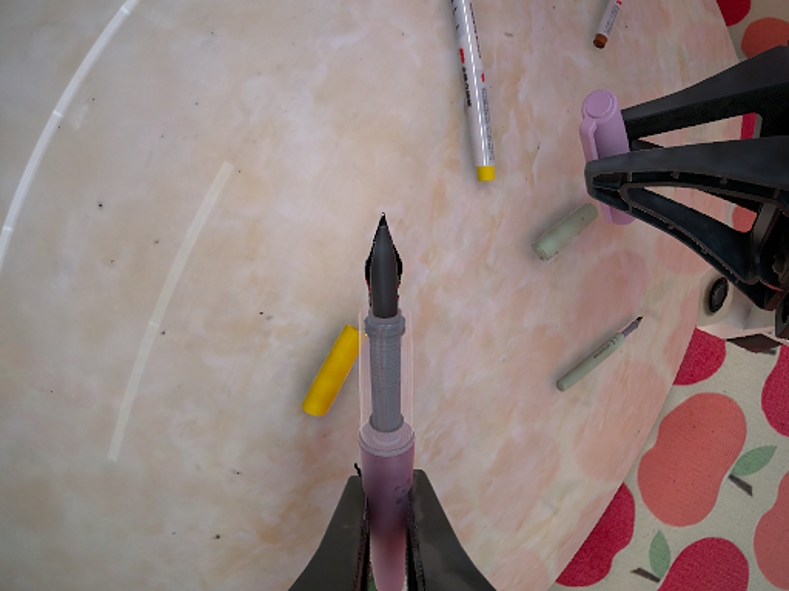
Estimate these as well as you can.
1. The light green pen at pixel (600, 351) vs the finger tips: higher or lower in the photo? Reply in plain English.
The light green pen at pixel (600, 351) is higher in the photo.
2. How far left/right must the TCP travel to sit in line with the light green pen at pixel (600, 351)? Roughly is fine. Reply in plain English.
Close to 6in to the right.
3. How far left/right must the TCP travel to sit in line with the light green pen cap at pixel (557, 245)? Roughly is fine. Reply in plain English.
Close to 4in to the right.
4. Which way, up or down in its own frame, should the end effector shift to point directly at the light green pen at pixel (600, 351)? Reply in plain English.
Move the gripper down.
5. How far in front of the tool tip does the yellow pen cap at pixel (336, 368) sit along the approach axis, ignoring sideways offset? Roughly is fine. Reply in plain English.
3in ahead.
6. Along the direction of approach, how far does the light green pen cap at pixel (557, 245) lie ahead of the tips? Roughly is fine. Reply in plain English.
5in.
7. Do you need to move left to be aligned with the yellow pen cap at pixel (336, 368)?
Yes.
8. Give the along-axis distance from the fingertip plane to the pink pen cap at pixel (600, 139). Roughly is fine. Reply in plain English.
Roughly 2in ahead of the tips.
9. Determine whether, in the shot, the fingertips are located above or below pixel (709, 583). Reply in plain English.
The fingertips appear above pixel (709, 583) in the shot.
